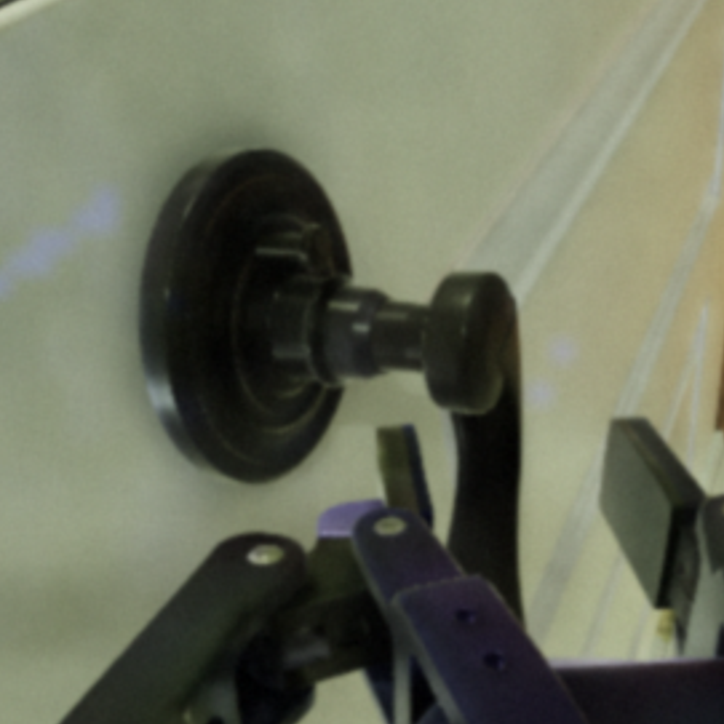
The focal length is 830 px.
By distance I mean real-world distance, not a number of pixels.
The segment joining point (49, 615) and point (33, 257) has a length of 56 millimetres.
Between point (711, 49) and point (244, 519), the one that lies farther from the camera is point (711, 49).
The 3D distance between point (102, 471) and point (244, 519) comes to 44 millimetres.
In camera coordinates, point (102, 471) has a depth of 143 millimetres.
